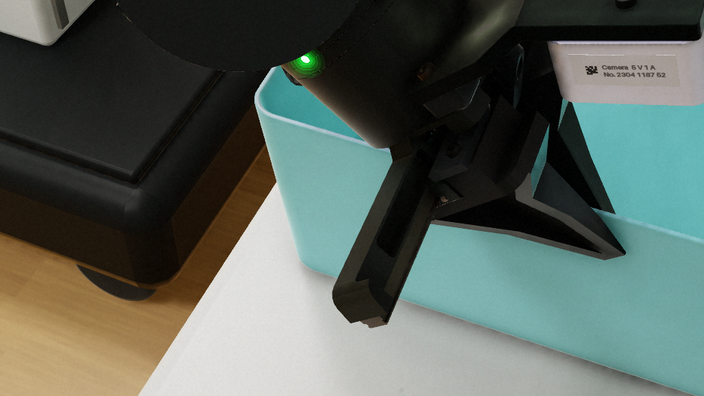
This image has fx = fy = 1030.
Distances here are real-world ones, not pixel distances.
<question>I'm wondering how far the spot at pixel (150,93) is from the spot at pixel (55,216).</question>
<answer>0.19 m</answer>
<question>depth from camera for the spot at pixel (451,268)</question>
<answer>0.42 m</answer>
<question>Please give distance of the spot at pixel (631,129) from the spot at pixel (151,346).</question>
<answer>0.90 m</answer>
